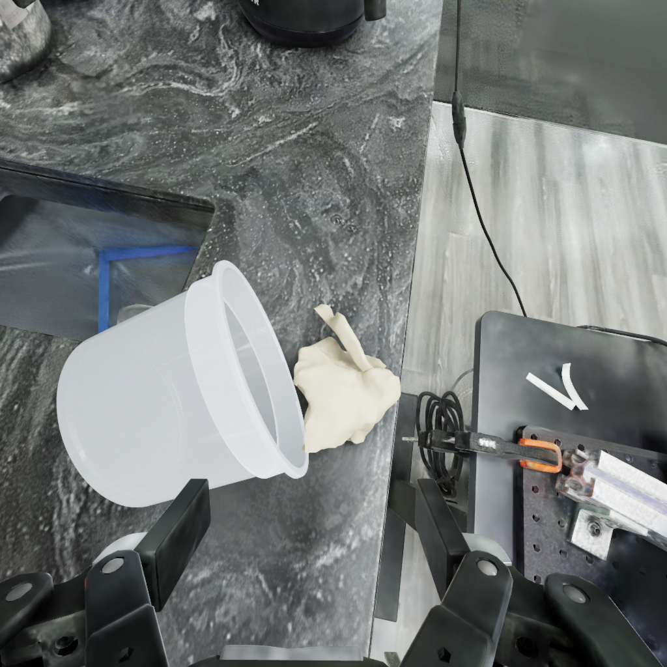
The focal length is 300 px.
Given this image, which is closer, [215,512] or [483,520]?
[215,512]

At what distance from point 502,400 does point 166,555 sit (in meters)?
0.35

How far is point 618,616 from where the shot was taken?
2.68 inches

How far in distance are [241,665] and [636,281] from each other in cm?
186.2

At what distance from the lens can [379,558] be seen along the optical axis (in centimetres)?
18.4

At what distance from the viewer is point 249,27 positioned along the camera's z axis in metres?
0.36

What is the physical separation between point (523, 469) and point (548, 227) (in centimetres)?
148.3

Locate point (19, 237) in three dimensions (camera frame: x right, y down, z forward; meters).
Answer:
(-0.400, -0.122, 0.386)

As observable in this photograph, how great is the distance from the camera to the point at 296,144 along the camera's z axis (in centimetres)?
29.9

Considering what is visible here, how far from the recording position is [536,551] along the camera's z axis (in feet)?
0.95

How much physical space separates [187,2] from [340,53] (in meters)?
0.20

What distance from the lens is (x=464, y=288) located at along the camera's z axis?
1255 millimetres

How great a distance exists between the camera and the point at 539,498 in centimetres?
30.4

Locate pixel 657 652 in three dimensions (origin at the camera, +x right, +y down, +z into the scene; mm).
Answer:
(285, 281, 267)

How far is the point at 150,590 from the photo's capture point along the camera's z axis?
0.289ft

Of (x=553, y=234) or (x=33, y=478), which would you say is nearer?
(x=33, y=478)

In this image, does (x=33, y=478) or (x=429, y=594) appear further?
(x=429, y=594)
